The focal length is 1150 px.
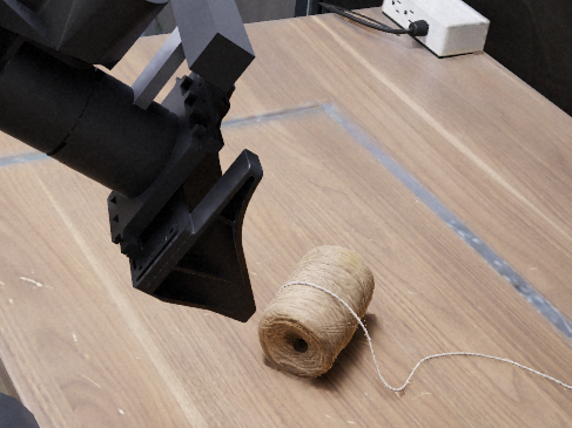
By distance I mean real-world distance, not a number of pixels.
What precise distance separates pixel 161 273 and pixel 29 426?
0.324 meters

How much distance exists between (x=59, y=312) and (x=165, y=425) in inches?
6.16

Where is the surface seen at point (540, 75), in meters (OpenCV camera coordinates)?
(0.321, -0.174, 1.441)

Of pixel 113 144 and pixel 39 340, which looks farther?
pixel 39 340

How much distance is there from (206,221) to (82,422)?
304 millimetres

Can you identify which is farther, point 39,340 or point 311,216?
point 311,216

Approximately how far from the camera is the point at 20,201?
3.591 feet

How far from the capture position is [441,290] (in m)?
1.052

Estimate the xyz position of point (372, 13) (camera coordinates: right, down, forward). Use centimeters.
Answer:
(11.6, -26.8, 153.3)

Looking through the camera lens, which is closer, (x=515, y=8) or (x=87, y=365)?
(x=87, y=365)

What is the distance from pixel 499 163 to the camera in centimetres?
125.0

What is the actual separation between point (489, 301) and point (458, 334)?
6.1 centimetres

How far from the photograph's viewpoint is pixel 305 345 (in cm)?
93.2

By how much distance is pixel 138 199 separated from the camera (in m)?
0.656

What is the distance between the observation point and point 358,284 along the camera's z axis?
37.49 inches

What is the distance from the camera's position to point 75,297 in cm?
98.8

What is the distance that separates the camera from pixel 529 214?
1.174 metres
